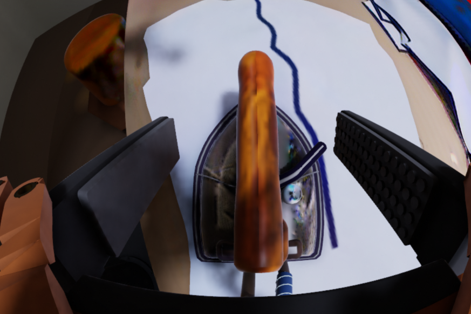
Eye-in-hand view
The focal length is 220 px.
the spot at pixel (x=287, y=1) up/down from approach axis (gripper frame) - up 16.4 cm
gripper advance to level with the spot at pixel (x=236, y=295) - 3.1 cm
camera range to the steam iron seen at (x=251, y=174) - 13.3 cm
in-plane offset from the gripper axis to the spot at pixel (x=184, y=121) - left 9.0 cm / down 4.0 cm
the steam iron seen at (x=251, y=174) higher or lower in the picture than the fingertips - lower
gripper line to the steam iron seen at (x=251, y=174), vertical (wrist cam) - down 3.3 cm
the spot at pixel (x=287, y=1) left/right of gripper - right
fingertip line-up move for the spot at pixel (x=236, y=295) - left 1.8 cm / down 20.7 cm
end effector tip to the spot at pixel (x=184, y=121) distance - 19.4 cm
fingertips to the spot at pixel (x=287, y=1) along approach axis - 32.7 cm
